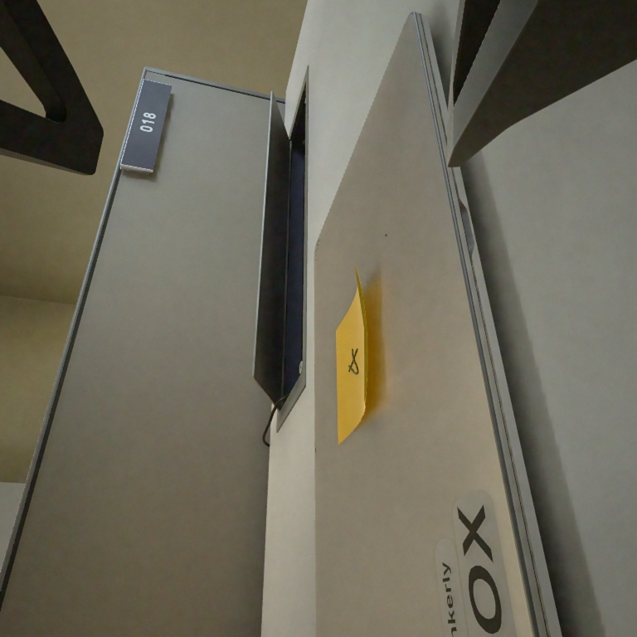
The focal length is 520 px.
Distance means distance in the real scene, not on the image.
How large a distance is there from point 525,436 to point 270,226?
0.530 m

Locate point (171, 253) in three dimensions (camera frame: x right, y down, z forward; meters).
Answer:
(-0.223, -0.099, 0.784)

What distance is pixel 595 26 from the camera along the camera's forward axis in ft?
0.171

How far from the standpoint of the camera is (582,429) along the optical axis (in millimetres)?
142

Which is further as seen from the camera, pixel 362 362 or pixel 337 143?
pixel 337 143

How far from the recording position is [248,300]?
77.9cm

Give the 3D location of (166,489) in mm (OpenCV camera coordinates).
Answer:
(-181, 204, 617)

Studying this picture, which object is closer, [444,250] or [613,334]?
[613,334]

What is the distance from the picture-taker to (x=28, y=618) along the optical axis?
52.2cm

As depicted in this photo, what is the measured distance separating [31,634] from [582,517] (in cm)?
58.2

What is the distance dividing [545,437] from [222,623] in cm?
53.2

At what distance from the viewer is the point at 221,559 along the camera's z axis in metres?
0.595

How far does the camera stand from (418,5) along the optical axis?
0.320 meters

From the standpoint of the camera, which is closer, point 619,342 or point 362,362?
point 619,342

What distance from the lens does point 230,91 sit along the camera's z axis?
3.300 ft

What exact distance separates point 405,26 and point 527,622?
0.956ft

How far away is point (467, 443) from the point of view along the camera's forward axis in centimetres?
17.0
